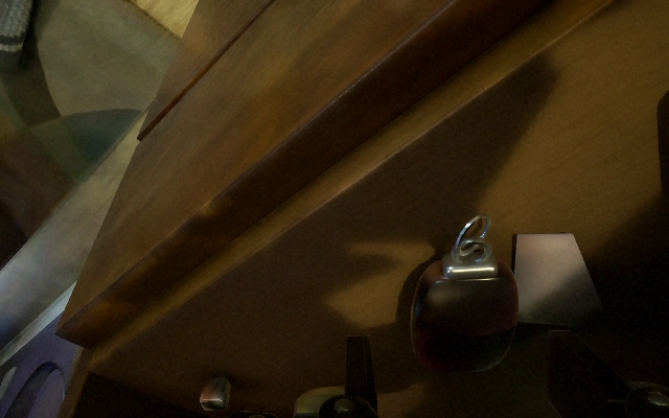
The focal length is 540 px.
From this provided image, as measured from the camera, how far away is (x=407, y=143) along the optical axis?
13.3cm

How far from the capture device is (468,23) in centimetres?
12.2

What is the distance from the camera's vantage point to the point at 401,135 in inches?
5.36

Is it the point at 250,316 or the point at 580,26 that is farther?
the point at 250,316

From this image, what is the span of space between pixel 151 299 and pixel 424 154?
0.121 metres

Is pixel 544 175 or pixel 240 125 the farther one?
pixel 240 125

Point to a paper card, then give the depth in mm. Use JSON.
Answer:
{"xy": [554, 265], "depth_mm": 162}

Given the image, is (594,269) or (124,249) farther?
(124,249)

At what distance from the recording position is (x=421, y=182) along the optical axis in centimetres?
14.1

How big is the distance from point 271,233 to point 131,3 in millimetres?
1254

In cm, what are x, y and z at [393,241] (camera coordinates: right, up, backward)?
(1.7, -1.0, -15.8)

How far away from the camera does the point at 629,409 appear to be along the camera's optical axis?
0.110m

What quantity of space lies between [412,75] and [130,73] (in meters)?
1.374

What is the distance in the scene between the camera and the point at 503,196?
0.473 feet

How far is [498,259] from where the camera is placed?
0.156 meters

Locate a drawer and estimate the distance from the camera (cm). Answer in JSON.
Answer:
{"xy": [283, 80], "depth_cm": 17.5}

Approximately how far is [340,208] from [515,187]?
4.7 cm

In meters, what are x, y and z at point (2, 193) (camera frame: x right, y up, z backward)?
(-1.022, 0.047, -1.668)

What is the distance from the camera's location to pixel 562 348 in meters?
0.145
